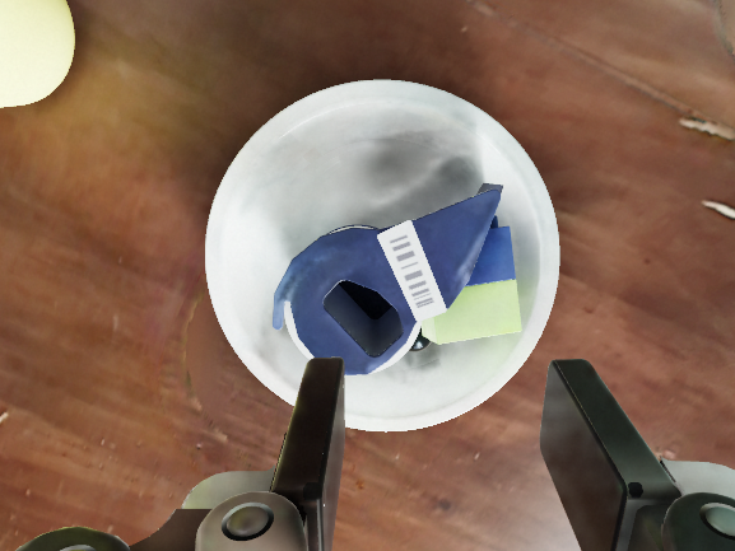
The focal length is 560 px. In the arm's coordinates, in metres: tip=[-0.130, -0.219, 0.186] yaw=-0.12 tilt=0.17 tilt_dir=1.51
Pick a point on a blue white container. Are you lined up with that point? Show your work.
Blue white container: at (373, 283)
Spot straight below the gripper: (421, 294)
Error right in the picture ≈ -0.016 m
Error up in the picture ≈ 0.004 m
Picture right, in the arm's axes = (cos(yaw), sin(yaw)) = (cos(-0.12), sin(-0.12)) = (0.993, -0.120)
Picture up, in the arm's axes = (-sin(yaw), cos(yaw)) = (0.120, 0.993)
Move = error right × picture right + error up × picture up = -0.016 × (0.993, -0.120) + 0.004 × (0.120, 0.993) = (-0.015, 0.006) m
Target = tip + move = (-0.130, -0.219) + (-0.015, 0.006) = (-0.145, -0.213) m
Distance to move = √((-0.015)² + 0.006²) = 0.016 m
Lined up (within 0.02 m)? 0.016 < 0.02, so yes
